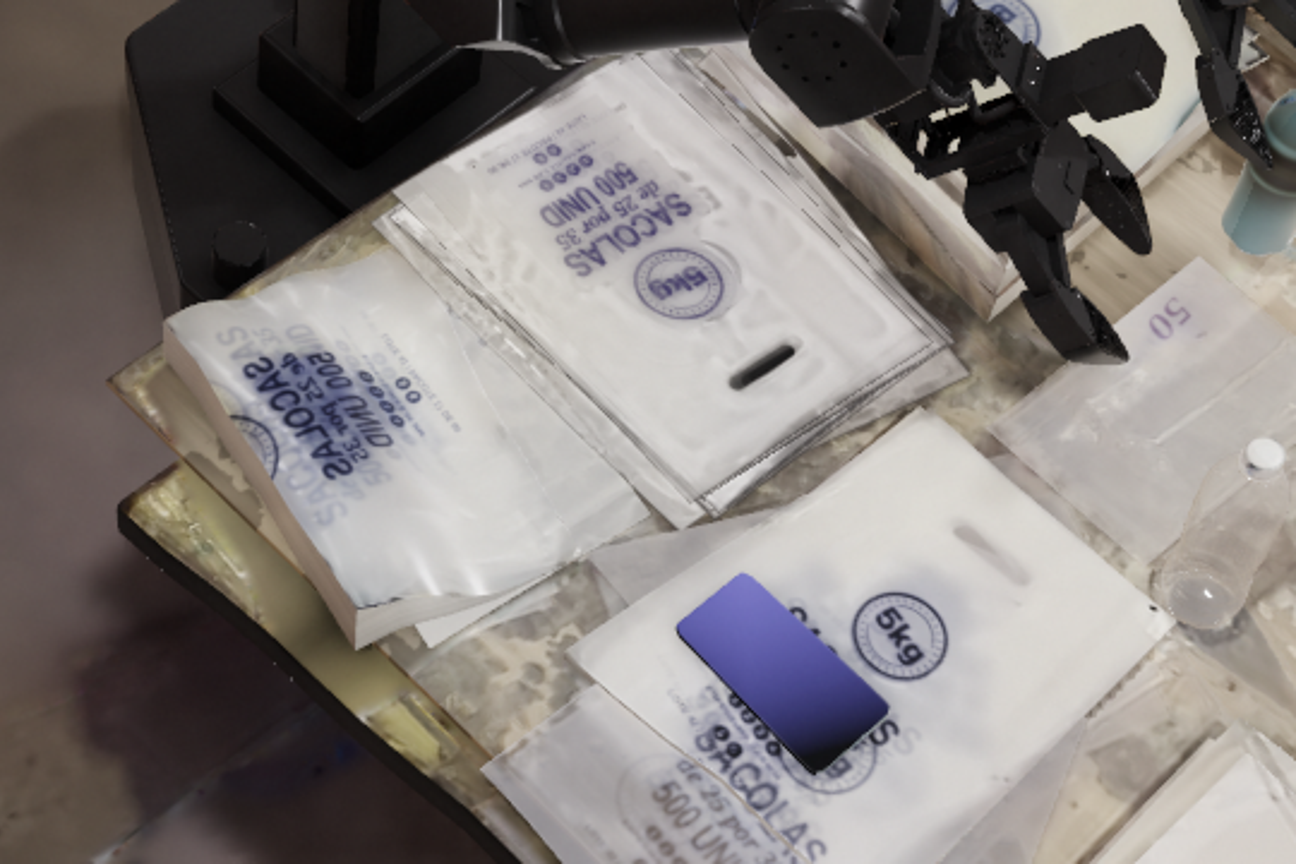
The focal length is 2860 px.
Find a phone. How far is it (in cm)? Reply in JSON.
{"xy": [786, 663], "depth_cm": 203.5}
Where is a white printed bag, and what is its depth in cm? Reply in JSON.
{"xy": [608, 286], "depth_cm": 220.9}
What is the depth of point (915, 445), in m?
2.16
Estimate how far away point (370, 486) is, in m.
2.05
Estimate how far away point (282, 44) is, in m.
2.78
